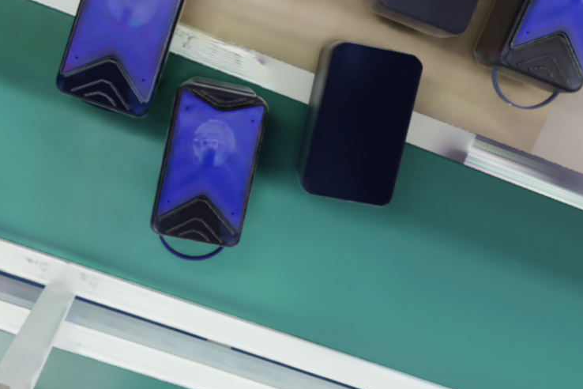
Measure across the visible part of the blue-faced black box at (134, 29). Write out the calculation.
Actual size: about 13.7 cm
Edge pixels: (76, 11), (172, 42)
Size in the image = sqrt((172 - 76)^2 + (42 - 11)^2) = 101 px
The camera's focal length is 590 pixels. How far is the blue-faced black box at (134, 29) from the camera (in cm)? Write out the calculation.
Depth = focal length * actual size / size in the image = 590 * 13.7 / 101 = 80.0 cm
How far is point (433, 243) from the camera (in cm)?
100.6
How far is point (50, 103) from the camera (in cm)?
93.3
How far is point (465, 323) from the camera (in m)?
1.03
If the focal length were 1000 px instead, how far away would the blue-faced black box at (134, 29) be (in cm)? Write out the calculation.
Depth = focal length * actual size / size in the image = 1000 * 13.7 / 101 = 135.6 cm
